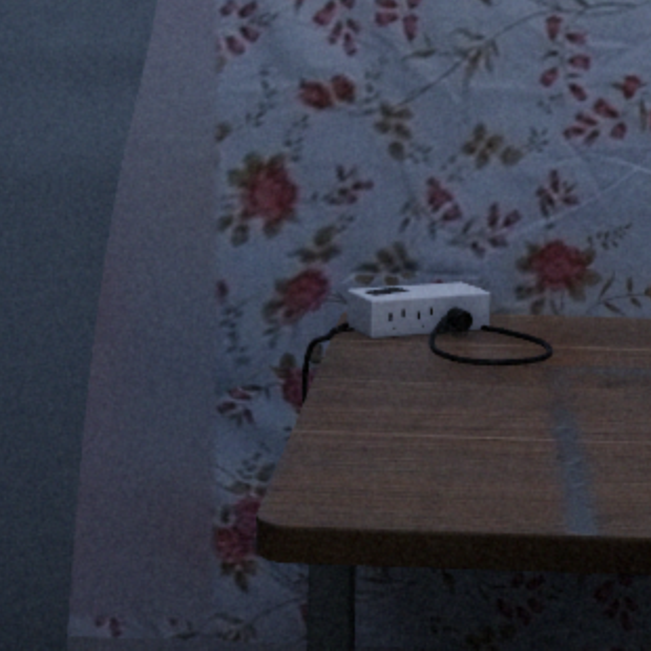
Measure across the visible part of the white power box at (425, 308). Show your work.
Physical size ≈ 15.1 cm
Endpoints: (346, 314), (489, 305)
Size in pixels = sqrt((489 - 346)^2 + (314 - 305)^2) = 143 px
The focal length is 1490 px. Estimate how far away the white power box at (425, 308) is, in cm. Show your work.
Depth = focal length * physical size / size in pixels = 1490 * 15.1 / 143 = 157.3 cm
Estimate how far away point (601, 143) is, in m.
1.660
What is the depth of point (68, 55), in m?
2.362
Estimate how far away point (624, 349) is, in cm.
150.4
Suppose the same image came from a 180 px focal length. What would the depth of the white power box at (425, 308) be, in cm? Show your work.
Depth = focal length * physical size / size in pixels = 180 * 15.1 / 143 = 19.0 cm
